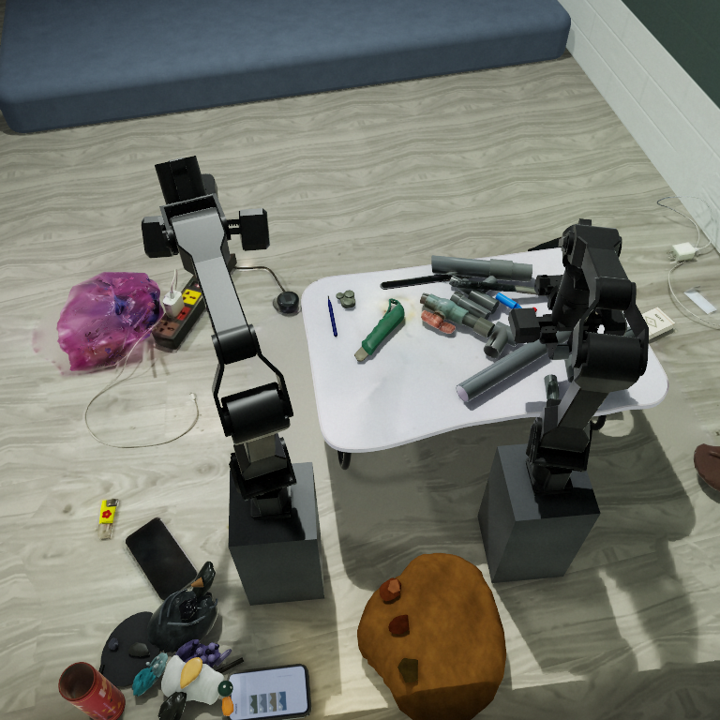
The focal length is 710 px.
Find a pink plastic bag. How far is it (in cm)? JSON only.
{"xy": [93, 304], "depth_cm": 166.1}
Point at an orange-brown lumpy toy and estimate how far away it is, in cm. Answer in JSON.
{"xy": [424, 659], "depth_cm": 119.2}
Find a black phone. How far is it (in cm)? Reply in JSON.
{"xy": [155, 561], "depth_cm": 138.7}
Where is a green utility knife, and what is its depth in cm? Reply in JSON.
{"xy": [397, 317], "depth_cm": 138.5}
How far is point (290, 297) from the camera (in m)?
1.78
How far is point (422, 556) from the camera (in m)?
1.30
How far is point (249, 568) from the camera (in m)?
1.20
